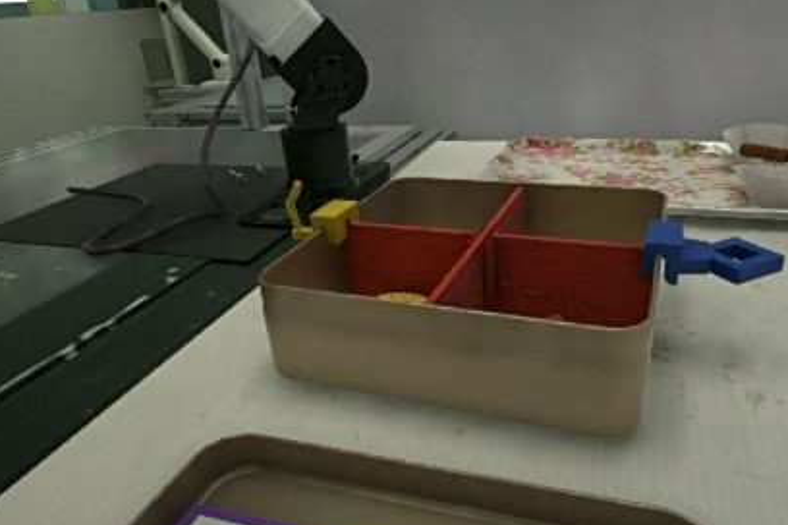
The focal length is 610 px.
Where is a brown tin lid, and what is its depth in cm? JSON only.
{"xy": [503, 518], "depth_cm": 22.3}
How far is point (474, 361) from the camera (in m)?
0.264
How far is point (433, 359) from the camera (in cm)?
27.2
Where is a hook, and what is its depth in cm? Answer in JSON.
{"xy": [333, 219], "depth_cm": 35.3}
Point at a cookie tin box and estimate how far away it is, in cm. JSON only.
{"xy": [474, 377], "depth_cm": 26.8}
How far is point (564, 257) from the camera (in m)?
0.324
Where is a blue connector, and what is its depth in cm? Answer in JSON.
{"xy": [700, 253], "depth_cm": 29.5}
